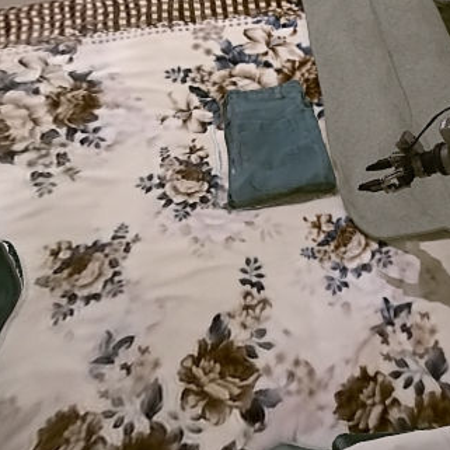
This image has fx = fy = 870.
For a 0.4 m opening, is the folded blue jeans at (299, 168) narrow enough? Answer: Yes.
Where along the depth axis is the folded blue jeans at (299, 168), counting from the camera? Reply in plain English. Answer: The image puts the folded blue jeans at (299, 168) at a depth of 2.04 m.
